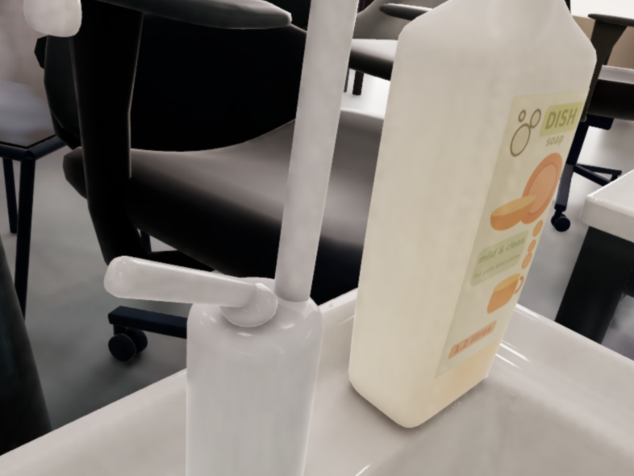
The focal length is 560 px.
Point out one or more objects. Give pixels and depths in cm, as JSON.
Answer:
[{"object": "white tap lever", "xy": [257, 306], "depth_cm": 20.5}, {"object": "office chair", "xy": [622, 99], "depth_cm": 172.6}, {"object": "dish soap pump bottle", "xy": [505, 116], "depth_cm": 24.1}]

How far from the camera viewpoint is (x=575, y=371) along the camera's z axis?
385 mm

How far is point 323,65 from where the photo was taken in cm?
18.7

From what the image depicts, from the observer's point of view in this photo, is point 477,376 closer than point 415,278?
No

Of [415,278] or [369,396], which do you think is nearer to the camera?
[415,278]

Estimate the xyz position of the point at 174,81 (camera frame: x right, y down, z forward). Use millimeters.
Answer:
(-189, -208, 763)

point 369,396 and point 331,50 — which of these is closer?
point 331,50

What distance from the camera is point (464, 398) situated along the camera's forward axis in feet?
1.188

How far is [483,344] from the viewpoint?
0.337 metres

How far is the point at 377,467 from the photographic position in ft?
0.992

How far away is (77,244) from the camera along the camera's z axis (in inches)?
57.23

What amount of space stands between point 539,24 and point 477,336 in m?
0.171

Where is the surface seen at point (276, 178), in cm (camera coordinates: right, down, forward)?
(-4.8, -7.1, 67.6)

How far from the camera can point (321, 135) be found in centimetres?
19.7

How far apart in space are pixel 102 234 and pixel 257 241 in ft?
0.727

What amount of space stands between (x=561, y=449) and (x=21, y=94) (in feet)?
3.956

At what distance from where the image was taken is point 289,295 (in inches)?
8.88

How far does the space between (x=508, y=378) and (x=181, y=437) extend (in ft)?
0.734
